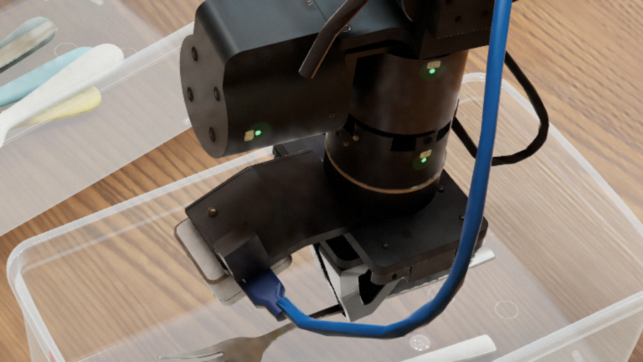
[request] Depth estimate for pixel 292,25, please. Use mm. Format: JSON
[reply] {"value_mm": 841}
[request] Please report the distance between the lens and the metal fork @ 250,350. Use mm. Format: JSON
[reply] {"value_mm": 1000}
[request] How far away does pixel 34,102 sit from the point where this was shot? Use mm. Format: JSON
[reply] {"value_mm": 1197}
